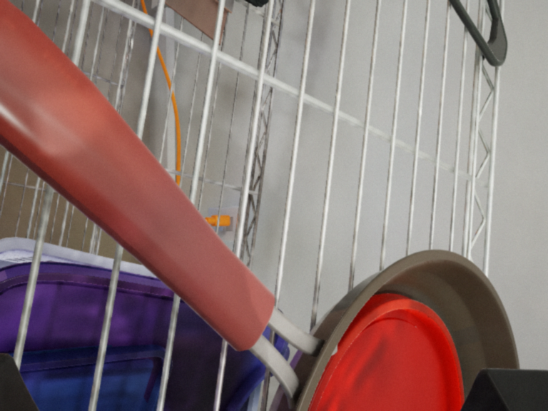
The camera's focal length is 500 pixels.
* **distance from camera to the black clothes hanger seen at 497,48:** 43.3 centimeters.
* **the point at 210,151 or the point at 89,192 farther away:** The point at 210,151.
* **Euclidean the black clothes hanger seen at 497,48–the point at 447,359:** 26.9 centimeters.
